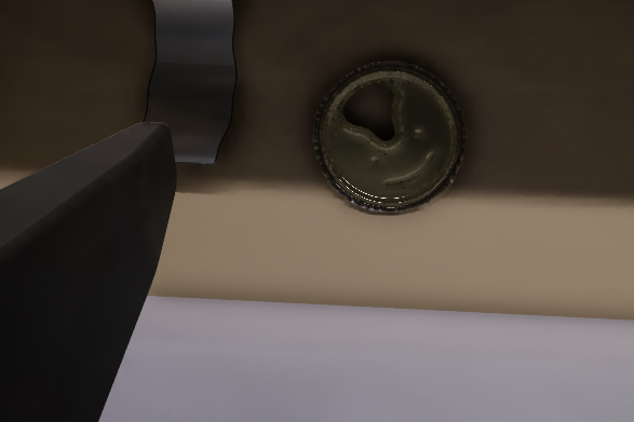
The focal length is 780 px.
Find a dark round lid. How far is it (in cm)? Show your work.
Location: (352, 160)
Opposite edges: (336, 84), (443, 191)
Apparent size = √((443 - 336)² + (191 - 84)²) = 151 px
True size ≈ 5.4 cm
Depth = focal length × true size / apparent size = 780 × 5.4 / 151 = 27.9 cm
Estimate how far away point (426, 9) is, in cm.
27.4
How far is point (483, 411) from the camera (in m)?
0.207
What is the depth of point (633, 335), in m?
0.267
